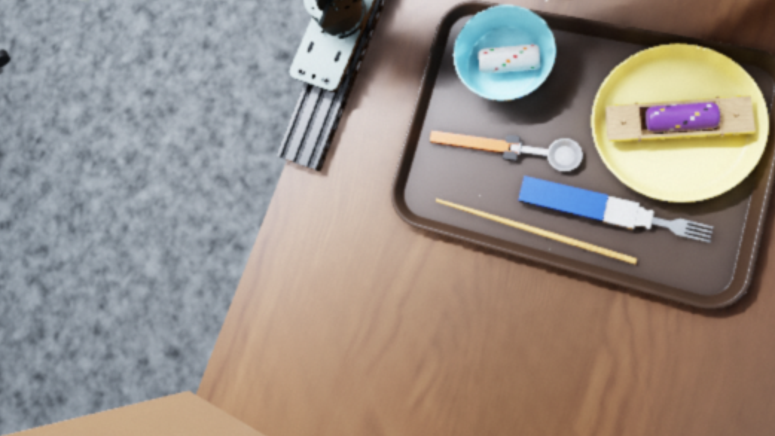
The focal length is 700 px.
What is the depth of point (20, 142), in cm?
198.2
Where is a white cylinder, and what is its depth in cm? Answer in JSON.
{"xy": [522, 58], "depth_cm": 83.8}
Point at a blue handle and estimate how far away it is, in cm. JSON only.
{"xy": [577, 200], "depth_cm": 80.7}
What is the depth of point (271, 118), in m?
1.785
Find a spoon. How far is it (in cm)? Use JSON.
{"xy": [563, 149], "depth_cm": 83.4}
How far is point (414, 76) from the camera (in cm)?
91.0
